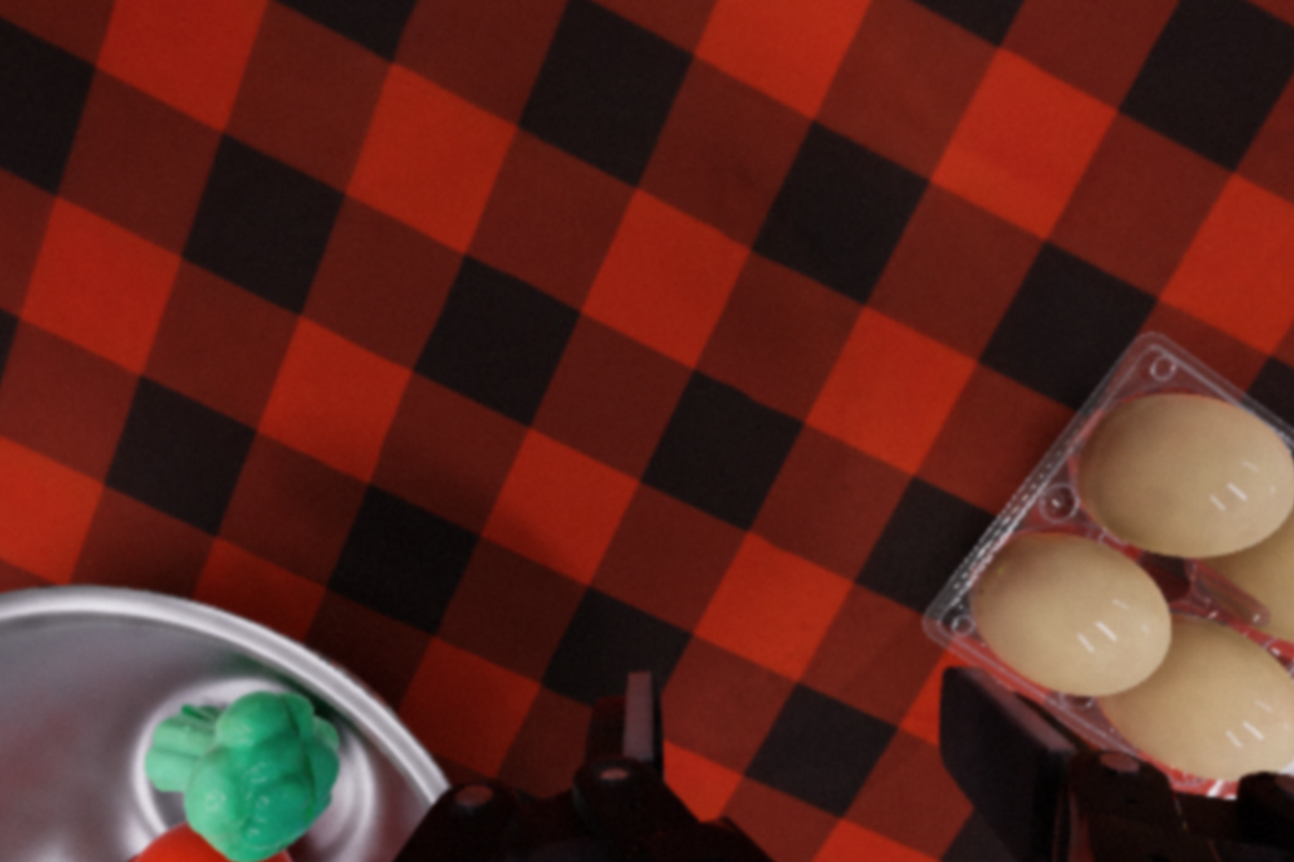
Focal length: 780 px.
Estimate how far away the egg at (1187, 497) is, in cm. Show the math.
Actual span ~ 4.4 cm
Endpoints: (1187, 394), (1187, 557)
Apparent span = 557 - 394 = 163 px
Depth = focal length * actual span / apparent span = 780 * 4.4 / 163 = 21.1 cm
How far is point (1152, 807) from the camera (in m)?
0.104
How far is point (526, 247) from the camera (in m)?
0.244
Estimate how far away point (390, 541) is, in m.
0.265
